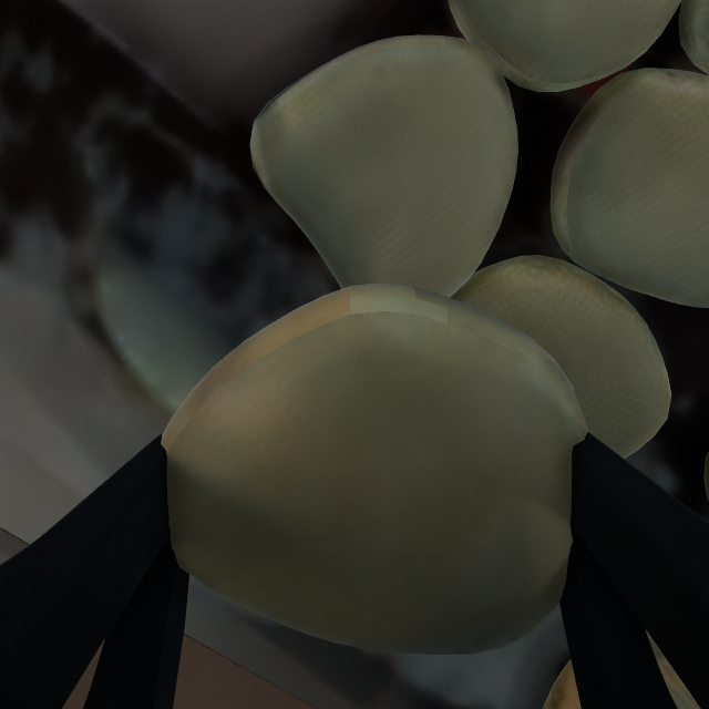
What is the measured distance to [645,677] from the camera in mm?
97

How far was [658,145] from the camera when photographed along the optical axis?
155mm

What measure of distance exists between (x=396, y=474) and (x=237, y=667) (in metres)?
1.30

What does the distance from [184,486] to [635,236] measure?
0.332ft

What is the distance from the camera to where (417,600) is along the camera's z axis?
105 millimetres

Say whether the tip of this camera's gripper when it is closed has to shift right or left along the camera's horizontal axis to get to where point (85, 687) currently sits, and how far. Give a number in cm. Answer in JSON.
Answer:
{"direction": "left", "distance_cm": 42.2}

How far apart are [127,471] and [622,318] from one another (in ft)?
0.36

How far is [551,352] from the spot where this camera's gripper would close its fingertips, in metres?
0.07

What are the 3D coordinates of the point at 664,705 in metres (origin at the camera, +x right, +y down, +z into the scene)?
(0.035, 0.040, 0.095)

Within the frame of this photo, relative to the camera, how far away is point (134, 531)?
3.56 inches

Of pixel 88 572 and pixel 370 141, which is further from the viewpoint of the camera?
pixel 370 141

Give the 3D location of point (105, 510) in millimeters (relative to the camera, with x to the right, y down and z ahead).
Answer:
(-26, 16, 88)

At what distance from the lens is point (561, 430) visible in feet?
0.33

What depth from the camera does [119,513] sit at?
8.7 centimetres

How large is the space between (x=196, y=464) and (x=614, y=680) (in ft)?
0.18

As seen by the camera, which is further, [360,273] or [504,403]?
[360,273]

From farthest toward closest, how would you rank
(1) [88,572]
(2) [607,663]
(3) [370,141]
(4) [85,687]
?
1. (4) [85,687]
2. (3) [370,141]
3. (2) [607,663]
4. (1) [88,572]

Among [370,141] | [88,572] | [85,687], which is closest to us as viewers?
[88,572]

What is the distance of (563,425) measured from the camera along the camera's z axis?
0.331ft

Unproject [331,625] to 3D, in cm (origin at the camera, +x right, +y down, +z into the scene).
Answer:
(-0.3, 3.5, 10.7)

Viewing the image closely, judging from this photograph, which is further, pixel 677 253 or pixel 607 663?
pixel 677 253

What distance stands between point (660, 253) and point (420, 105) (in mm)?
54

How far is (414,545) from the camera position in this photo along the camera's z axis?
103 mm

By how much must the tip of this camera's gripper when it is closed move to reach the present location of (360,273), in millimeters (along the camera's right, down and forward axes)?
(-1, -31, 44)

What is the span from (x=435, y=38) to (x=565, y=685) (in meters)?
0.15

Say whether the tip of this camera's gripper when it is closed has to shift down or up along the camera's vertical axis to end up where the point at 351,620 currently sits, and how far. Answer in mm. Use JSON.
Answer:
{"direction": "down", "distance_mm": 19}

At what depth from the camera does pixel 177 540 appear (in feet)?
0.34
